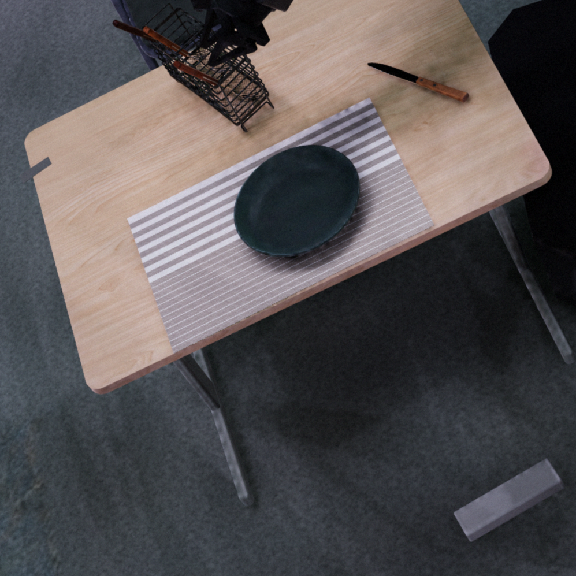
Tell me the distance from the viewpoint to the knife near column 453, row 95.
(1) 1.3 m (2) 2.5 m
(2)
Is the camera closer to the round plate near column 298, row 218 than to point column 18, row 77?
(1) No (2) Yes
(2)
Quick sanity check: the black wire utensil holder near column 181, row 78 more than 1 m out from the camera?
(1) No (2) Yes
(2)
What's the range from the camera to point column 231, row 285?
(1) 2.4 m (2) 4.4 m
(1)
